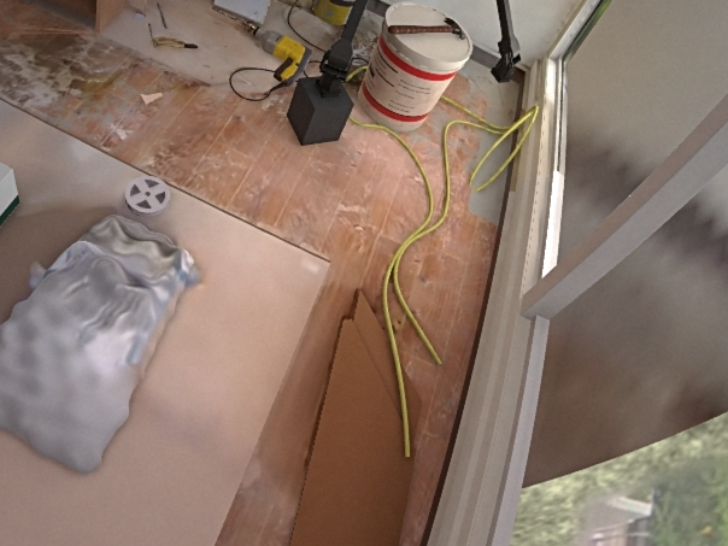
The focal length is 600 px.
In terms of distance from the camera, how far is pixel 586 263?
135.3 centimetres

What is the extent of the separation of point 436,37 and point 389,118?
33.5cm

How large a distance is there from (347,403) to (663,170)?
3.093 ft

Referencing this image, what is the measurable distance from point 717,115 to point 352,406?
3.587 feet

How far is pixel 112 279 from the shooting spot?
53.41 inches

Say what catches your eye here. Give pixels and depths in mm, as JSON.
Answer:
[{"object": "brown cardboard sheet", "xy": [357, 464], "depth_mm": 1448}, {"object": "empty spool", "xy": [142, 191], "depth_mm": 1600}, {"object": "crumpled sack", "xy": [103, 324], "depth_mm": 1326}]

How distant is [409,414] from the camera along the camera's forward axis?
5.152ft

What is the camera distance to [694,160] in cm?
103.7

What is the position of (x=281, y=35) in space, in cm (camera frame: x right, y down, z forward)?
(-30.5, -87.7, 207.8)

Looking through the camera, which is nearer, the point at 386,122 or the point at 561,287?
the point at 561,287

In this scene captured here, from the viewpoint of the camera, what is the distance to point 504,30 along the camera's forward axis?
204.2cm

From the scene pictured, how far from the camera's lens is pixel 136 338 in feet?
4.440

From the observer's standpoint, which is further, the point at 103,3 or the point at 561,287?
the point at 103,3

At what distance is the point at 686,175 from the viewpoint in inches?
42.12

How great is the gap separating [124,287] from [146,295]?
0.058m

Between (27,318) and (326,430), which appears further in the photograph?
(326,430)

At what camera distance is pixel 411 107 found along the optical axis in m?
1.993

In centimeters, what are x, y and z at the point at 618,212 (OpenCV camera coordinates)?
(57.5, -12.5, 126.0)
